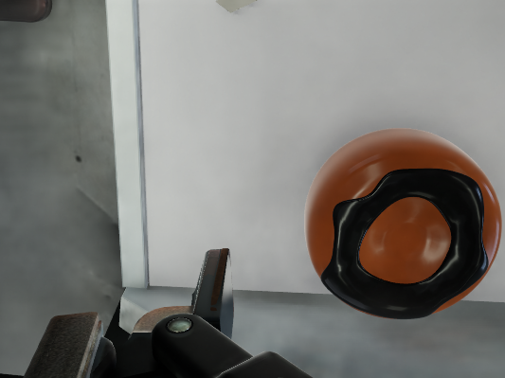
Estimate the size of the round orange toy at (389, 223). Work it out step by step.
Physical size ≈ 5.8 cm
Edge pixels: (304, 223), (501, 223)
Apparent size = 501 - 304 = 197 px
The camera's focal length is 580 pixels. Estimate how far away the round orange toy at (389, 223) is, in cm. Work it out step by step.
Distance from the camera = focal length × physical size / apparent size = 580 × 5.8 / 197 = 17.1 cm
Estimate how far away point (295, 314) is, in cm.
20.6
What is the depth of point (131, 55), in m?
0.177
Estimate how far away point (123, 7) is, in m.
0.172
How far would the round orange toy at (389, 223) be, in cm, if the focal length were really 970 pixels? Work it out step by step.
Distance from the camera = focal length × physical size / apparent size = 970 × 5.8 / 197 = 28.6 cm
